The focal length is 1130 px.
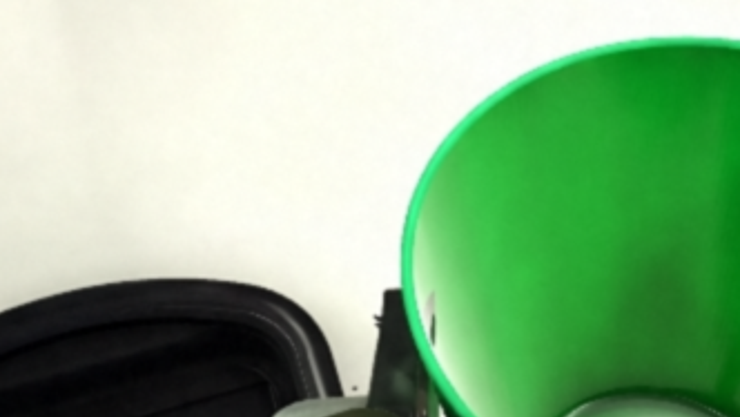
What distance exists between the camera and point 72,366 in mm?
362

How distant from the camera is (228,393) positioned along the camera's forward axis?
14.77 inches

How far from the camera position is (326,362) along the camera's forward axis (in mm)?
352

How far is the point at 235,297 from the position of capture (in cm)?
36.2

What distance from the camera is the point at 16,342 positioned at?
36.0cm

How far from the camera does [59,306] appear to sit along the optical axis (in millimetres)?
363

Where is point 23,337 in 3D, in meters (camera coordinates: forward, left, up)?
(0.360, 0.106, -0.040)

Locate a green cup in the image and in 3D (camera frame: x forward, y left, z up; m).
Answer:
(727, 398), at (0.200, -0.066, -0.035)

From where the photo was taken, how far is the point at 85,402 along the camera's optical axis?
0.376 m

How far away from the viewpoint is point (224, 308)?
36.1cm

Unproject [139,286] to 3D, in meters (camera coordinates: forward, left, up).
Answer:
(0.366, 0.072, -0.025)
